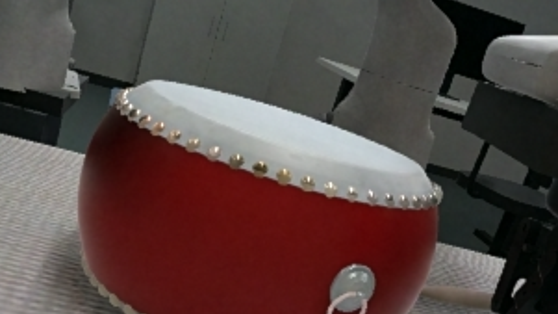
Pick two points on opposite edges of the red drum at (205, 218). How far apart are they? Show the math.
Real size ~ 21.5 cm
Opposite edges: (80, 176), (420, 290)
Apparent size = sqrt((420 - 80)**2 + (290 - 176)**2) = 359 px
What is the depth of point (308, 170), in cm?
36.4
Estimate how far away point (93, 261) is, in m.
0.415
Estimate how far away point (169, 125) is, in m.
0.377
